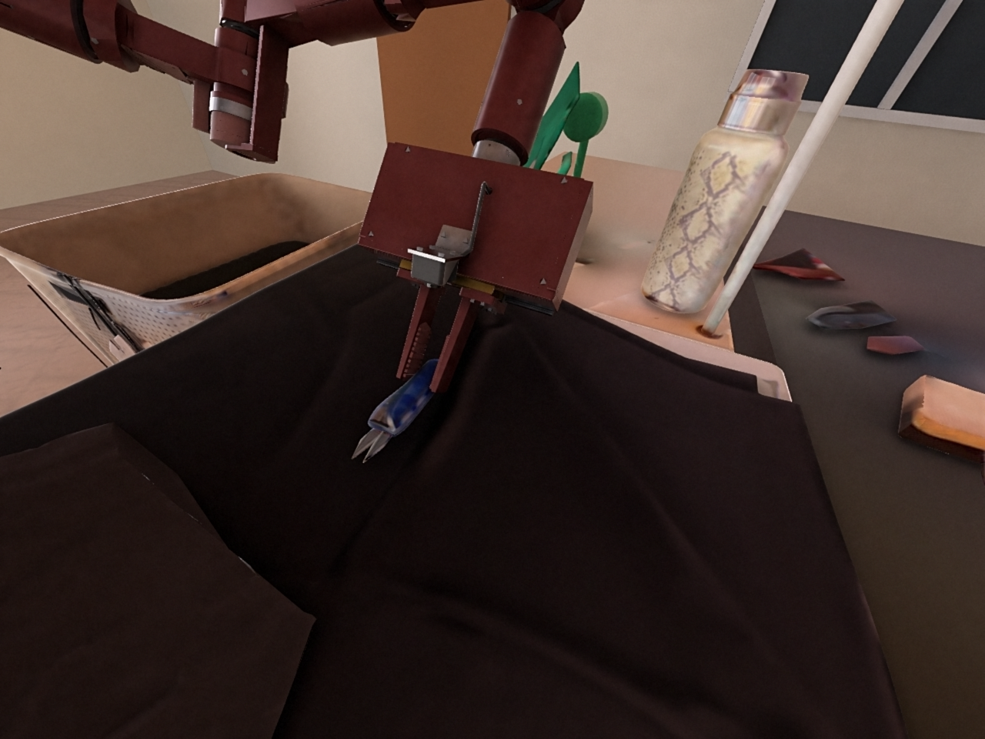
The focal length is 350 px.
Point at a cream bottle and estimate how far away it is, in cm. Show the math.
Pixel: (723, 196)
Opposite edges: (674, 197), (746, 235)
Span in the image = √((746 − 674)² + (235 − 197)²) = 81 px
Physical span ≈ 9.0 cm
Depth = focal length × physical span ÷ span in the image = 350 × 9.0 ÷ 81 = 38.9 cm
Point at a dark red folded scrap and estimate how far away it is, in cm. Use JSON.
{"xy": [793, 264], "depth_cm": 65.0}
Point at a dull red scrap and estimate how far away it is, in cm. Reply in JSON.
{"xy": [883, 347], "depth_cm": 46.5}
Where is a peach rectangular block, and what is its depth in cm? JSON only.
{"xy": [962, 429], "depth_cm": 33.7}
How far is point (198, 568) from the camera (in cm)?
18.1
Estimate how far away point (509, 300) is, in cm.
27.4
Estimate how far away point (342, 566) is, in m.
0.197
